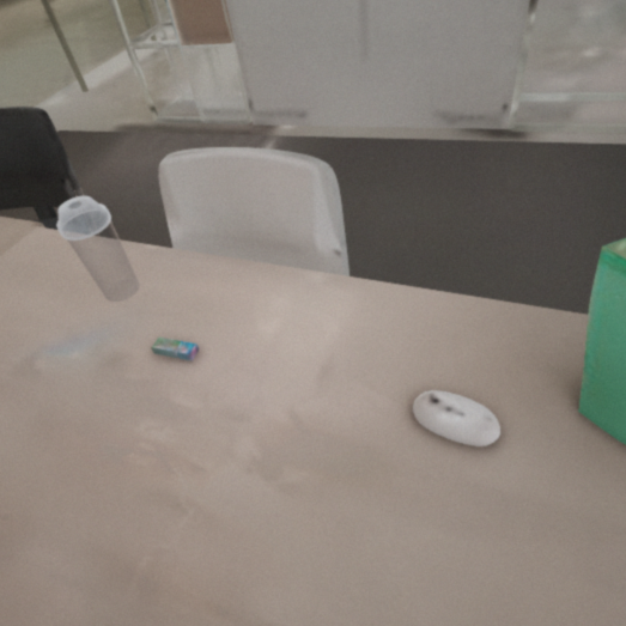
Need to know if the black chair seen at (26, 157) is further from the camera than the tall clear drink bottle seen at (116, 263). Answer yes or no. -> Yes
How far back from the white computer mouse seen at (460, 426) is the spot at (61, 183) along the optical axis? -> 1.04 m farther.
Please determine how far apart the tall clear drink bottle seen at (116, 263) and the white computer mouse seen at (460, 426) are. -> 0.68 m
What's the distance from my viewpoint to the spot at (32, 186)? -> It's 1.73 m away.
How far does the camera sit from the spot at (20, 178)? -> Roughly 1.73 m.
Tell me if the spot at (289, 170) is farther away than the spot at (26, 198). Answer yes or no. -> No
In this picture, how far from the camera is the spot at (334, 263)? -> Estimated at 1.09 m.
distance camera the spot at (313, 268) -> Somewhere near 1.14 m.
